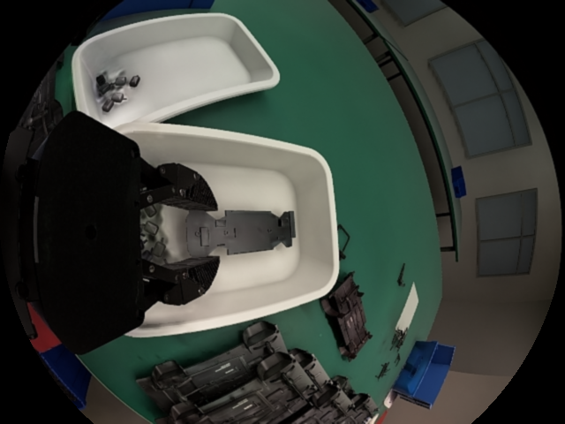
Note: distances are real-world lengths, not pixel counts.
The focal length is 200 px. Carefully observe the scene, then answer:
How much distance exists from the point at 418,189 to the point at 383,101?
37.2 centimetres

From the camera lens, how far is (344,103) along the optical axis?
0.408m

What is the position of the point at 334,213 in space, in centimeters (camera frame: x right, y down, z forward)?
(6.6, 0.2, 24.4)

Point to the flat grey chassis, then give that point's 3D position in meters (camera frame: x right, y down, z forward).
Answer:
(236, 235), at (-0.048, 0.024, 0.199)

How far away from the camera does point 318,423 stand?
163 mm

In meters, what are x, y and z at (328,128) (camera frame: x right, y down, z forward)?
(0.091, -0.164, 0.354)

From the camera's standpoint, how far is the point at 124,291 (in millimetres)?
53

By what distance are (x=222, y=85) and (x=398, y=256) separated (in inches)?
22.25

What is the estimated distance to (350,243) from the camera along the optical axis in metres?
0.347

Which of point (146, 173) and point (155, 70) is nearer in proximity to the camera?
point (146, 173)

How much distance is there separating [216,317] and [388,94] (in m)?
0.937

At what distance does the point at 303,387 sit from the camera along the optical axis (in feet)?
0.554

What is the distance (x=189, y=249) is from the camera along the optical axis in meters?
0.166

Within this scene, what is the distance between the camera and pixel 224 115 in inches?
9.27

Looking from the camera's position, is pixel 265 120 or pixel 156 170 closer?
pixel 156 170

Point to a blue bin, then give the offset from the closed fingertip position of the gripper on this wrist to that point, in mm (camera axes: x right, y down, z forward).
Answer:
[437, 360], offset (862, 733, 369)

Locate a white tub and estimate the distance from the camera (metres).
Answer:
(171, 64), 0.190 metres

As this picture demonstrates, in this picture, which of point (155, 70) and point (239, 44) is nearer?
point (155, 70)

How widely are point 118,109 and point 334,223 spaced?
1.010ft

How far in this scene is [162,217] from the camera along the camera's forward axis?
18.0 cm
